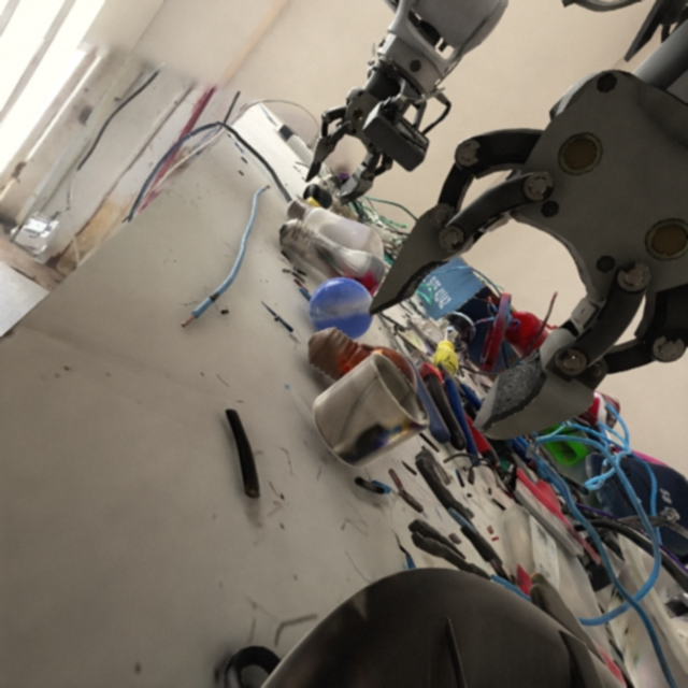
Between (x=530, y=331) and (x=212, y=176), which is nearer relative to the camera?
(x=212, y=176)

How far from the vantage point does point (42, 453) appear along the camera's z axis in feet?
0.37

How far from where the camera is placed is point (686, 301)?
0.491 ft

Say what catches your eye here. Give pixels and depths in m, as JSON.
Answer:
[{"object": "shiny silver cylinder", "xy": [345, 416], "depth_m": 0.193}, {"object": "red lamp fixture", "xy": [522, 323], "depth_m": 0.631}]

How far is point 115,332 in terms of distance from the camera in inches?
6.40

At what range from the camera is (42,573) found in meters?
0.09

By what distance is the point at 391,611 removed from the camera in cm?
9.0

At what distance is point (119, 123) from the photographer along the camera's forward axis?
1491mm

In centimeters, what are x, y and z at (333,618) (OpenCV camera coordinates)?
(-0.2, 4.7, 7.8)

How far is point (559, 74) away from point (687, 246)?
5.934 feet

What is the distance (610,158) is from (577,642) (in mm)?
154

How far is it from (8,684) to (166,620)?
0.03m

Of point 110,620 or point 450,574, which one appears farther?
point 450,574

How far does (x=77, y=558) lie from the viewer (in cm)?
10.1

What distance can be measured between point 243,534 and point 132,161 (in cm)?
171.6

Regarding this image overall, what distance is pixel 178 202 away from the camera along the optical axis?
0.30m

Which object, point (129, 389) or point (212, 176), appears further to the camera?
point (212, 176)

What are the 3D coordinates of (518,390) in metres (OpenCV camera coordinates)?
(0.068, 0.018, 0.176)
